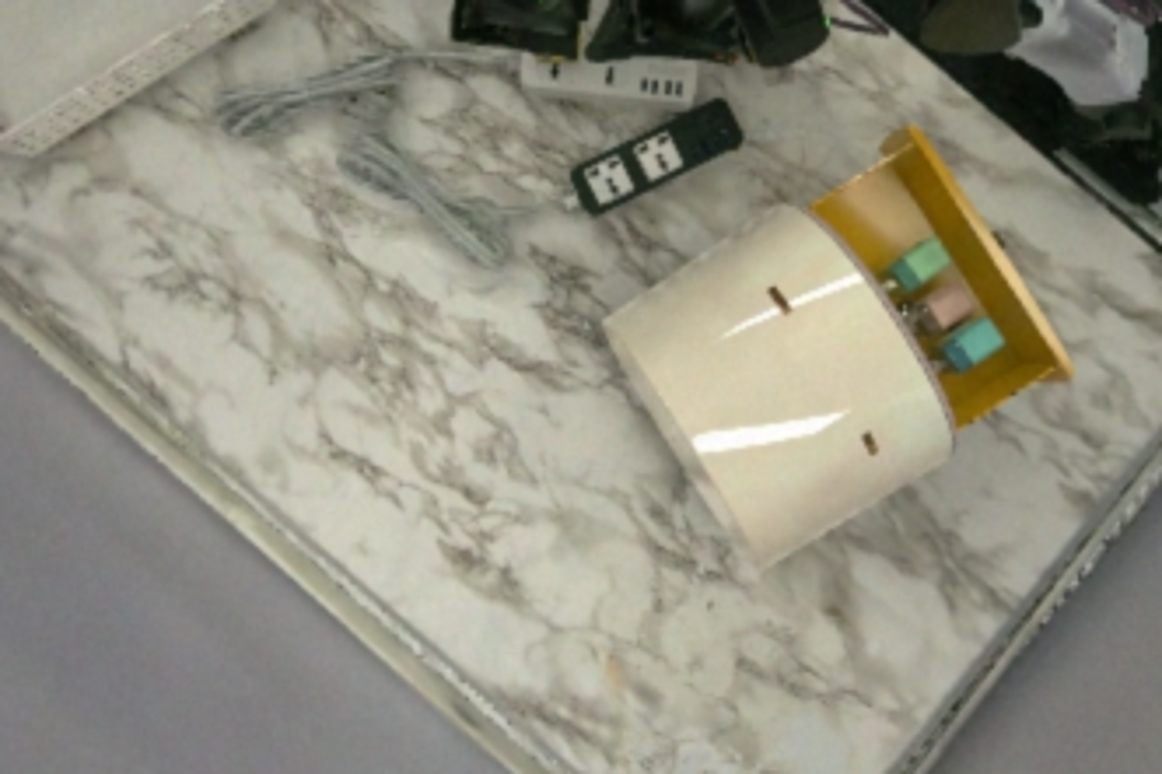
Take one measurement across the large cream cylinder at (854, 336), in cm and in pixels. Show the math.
Physical size ≈ 30.0 cm
Edges: (672, 450), (1004, 243)
Size in the image = √((1004 - 672)² + (450 - 243)²) = 391 px
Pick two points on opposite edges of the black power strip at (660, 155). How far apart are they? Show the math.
Physical size ≈ 16.8 cm
Edges: (567, 203), (734, 119)
Size in the image = √((734 - 567)² + (203 - 119)²) = 187 px
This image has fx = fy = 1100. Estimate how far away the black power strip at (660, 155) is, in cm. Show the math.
Distance = focal length · physical size / size in the image = 1100 · 16.8 / 187 = 98.8 cm
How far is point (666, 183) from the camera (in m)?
0.99
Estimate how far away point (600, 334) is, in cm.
99.6
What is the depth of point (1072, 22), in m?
0.77
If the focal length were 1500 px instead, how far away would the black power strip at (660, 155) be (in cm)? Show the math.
Distance = focal length · physical size / size in the image = 1500 · 16.8 / 187 = 134.8 cm
